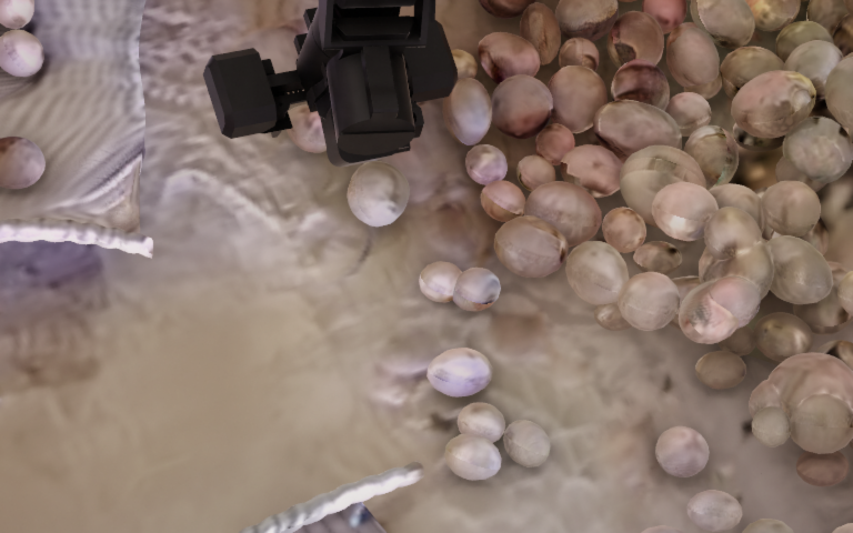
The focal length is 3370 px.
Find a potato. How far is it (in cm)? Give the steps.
Pixel: (509, 52)
Endpoints: (480, 62), (535, 49)
Apparent size = √((535 - 480)² + (62 - 49)²) = 57 px
True size ≈ 4.5 cm
Distance from the camera = focal length × true size / apparent size = 3370 × 4.5 / 57 = 266.1 cm
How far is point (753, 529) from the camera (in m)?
2.514
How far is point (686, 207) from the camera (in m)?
2.560
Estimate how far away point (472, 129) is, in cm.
263.0
